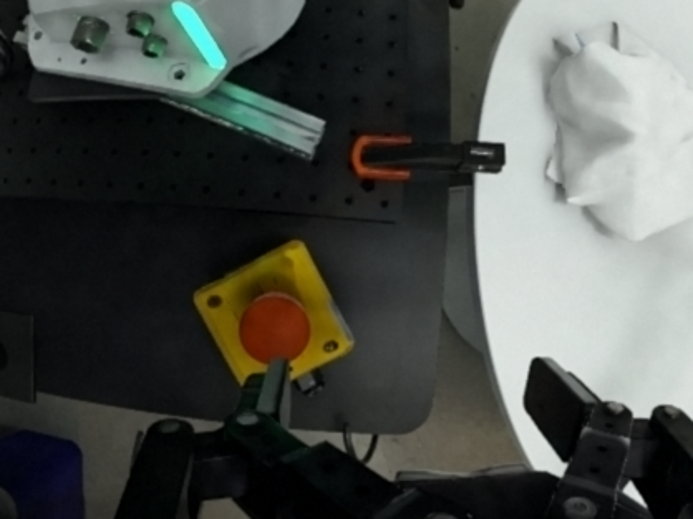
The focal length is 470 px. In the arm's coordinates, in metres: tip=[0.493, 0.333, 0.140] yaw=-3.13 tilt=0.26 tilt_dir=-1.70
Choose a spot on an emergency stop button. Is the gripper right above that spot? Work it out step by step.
Emergency stop button: at (257, 322)
Where the gripper would land: (355, 321)
Offset right in the image ≈ -0.061 m
Offset up in the image ≈ 0.010 m
Image right, in the arm's axes = (cos(yaw), sin(yaw)) = (cos(-3.13), sin(-3.13)) = (-1.000, -0.012)
Image up, in the arm's axes = (-sin(yaw), cos(yaw)) = (0.012, -1.000)
Move = offset right * image right + offset up * image up = -0.061 * (-1.000, -0.012) + 0.010 * (0.012, -1.000) = (0.061, -0.009) m
Goal = tip + move = (0.493, 0.333) + (0.061, -0.009) = (0.554, 0.324) m
Length of the move = sqrt(0.061^2 + (-0.009)^2) = 0.062 m
Lined up (within 0.02 m)? 0.062 >= 0.02, so no
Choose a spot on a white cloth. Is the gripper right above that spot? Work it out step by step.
White cloth: at (649, 111)
Where the gripper would land: (355, 321)
Offset right in the image ≈ 0.272 m
Offset up in the image ≈ 0.187 m
Image right, in the arm's axes = (cos(yaw), sin(yaw)) = (cos(-3.13), sin(-3.13)) = (-1.000, -0.012)
Image up, in the arm's axes = (-sin(yaw), cos(yaw)) = (0.012, -1.000)
Move = offset right * image right + offset up * image up = 0.272 * (-1.000, -0.012) + 0.187 * (0.012, -1.000) = (-0.270, -0.190) m
Goal = tip + move = (0.493, 0.333) + (-0.270, -0.190) = (0.223, 0.143) m
Length of the move = sqrt((-0.270)^2 + (-0.190)^2) = 0.330 m
Lined up (within 0.02 m)? 0.330 >= 0.02, so no
